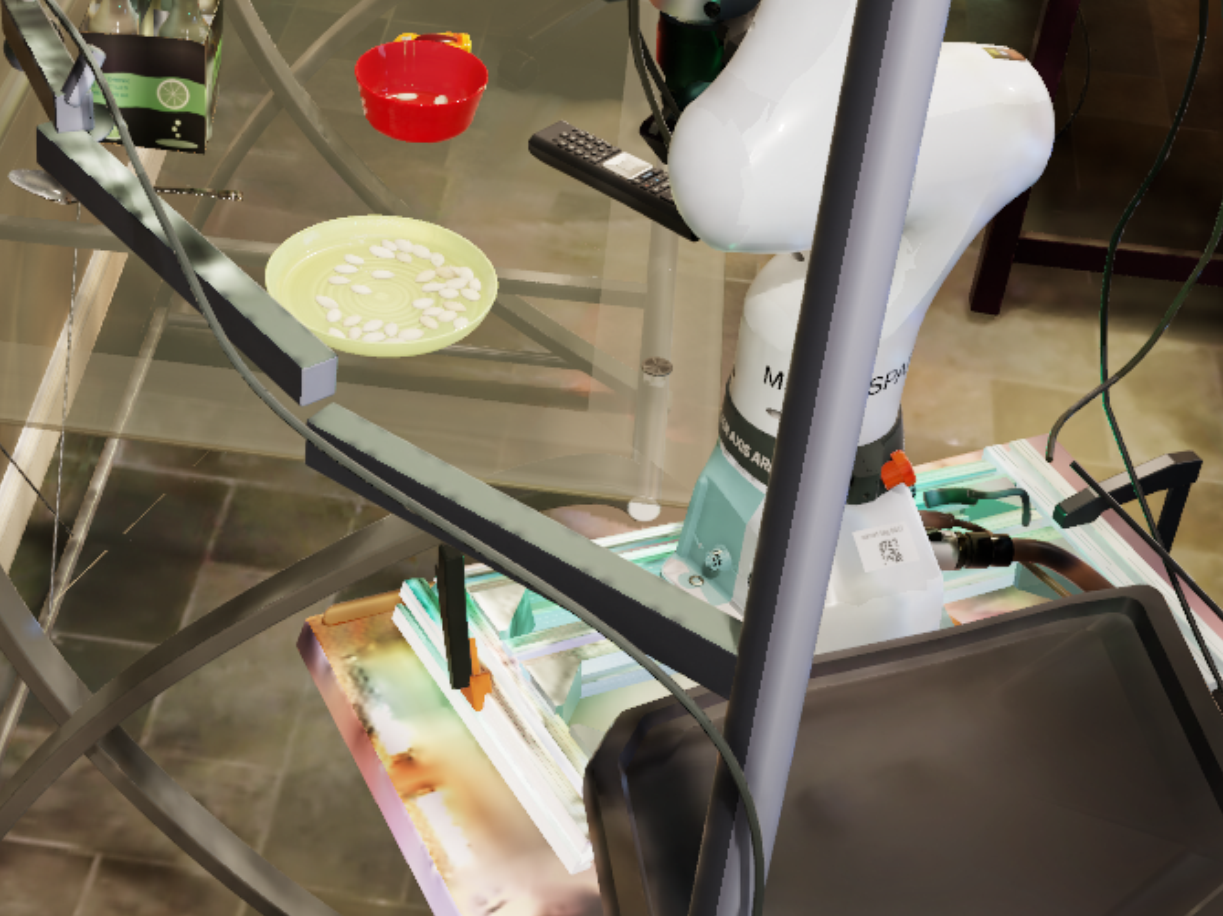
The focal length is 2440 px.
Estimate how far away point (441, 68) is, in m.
2.223
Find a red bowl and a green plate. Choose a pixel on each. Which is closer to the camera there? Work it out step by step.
Red bowl: at (450, 77), depth ≈ 222.2 cm
Green plate: at (315, 253), depth ≈ 200.4 cm
Compare the depths: 200.4 < 222.2
Closer: green plate
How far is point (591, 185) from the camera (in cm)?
211.3
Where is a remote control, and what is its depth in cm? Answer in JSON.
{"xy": [640, 189], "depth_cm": 207.8}
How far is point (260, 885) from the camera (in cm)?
214.1
